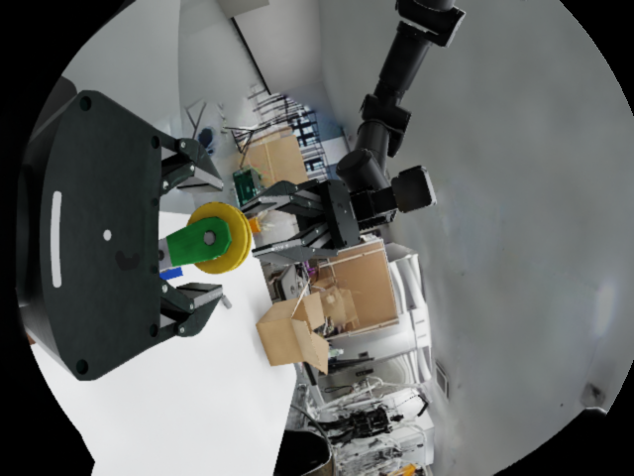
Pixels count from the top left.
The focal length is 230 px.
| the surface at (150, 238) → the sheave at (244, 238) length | 9.7 centimeters |
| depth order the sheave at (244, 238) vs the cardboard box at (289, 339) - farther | the cardboard box |
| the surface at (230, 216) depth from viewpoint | 16.5 centimeters |
